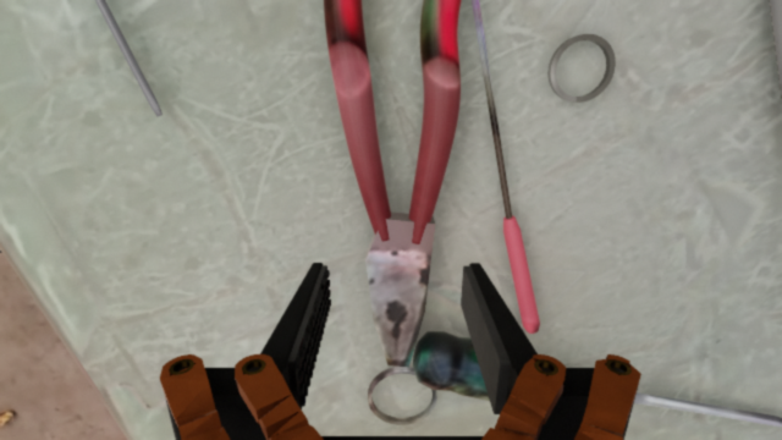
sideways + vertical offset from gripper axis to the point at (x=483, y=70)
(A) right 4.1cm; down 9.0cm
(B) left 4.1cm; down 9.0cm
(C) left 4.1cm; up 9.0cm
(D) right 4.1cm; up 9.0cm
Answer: (D)
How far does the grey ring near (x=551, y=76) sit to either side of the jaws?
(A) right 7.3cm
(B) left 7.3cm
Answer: (A)
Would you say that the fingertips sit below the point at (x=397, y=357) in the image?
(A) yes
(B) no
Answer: (B)
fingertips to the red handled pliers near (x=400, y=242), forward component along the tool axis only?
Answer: 2.6cm
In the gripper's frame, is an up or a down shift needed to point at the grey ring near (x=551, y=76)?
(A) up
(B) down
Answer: (A)
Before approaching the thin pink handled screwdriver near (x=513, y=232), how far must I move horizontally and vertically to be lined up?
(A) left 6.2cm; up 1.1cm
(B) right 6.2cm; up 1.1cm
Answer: (B)
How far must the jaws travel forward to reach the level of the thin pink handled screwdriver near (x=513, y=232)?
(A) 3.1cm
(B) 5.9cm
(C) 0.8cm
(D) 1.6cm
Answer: (A)
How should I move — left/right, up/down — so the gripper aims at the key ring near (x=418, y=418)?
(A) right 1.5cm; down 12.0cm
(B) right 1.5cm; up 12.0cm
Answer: (A)
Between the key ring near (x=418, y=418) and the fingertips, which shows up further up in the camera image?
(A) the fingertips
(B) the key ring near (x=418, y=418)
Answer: (A)
